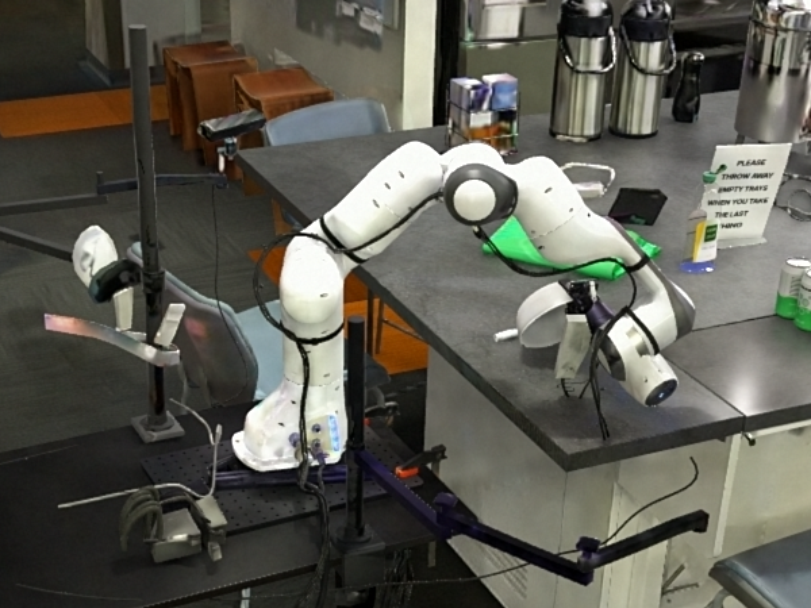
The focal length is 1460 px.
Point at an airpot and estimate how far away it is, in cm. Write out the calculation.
Location: (640, 93)
Edges: (615, 66), (670, 72)
Span in pixels = sqrt((670 - 615)^2 + (72 - 66)^2) = 55 px
True span: about 15.8 cm
Distance = focal length * true span / span in pixels = 1460 * 15.8 / 55 = 419.4 cm
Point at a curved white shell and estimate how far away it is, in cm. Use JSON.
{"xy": [531, 333], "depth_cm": 293.4}
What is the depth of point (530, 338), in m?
2.929
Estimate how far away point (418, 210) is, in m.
2.429
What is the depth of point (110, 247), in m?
2.700
